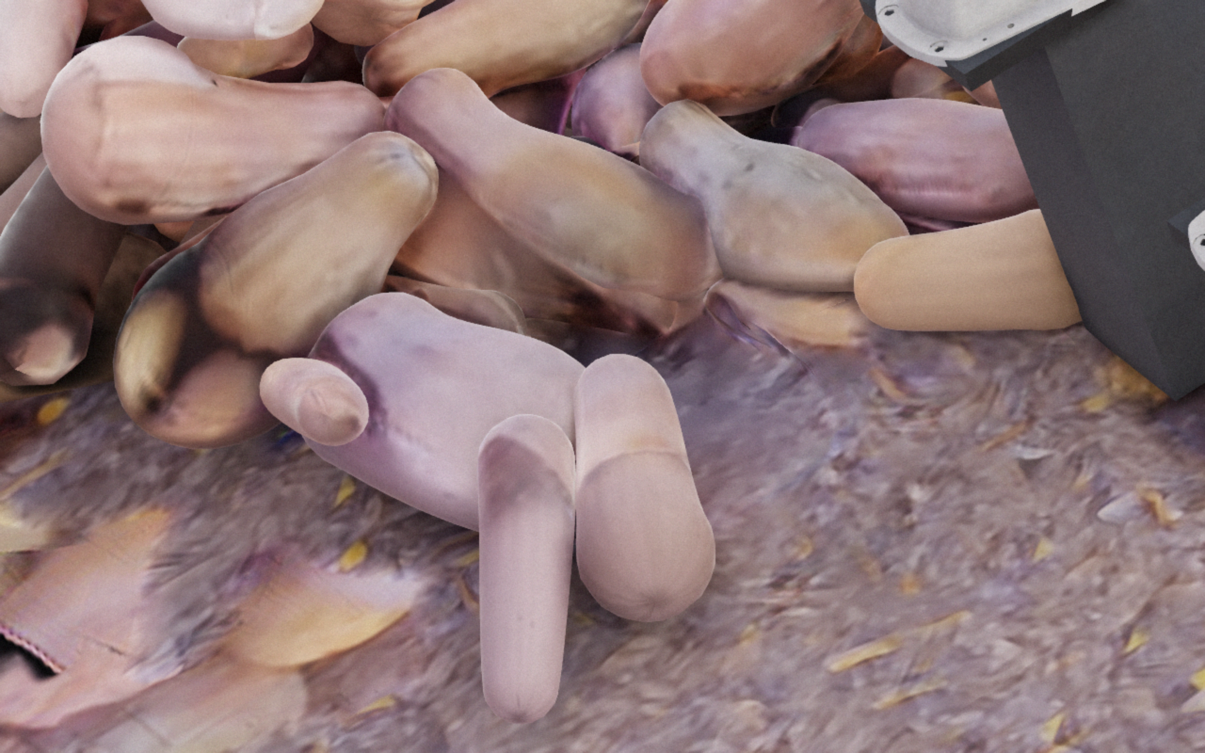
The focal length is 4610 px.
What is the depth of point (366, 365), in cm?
387.7
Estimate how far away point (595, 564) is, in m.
3.63
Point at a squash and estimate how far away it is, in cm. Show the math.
Pixel: (795, 203)
Endpoints: (734, 278), (792, 146)
Apparent size = sqrt((792 - 734)^2 + (278 - 146)^2) = 144 px
True size ≈ 12.3 cm
Distance = focal length * true size / apparent size = 4610 * 12.3 / 144 = 393.8 cm
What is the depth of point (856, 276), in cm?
382.5
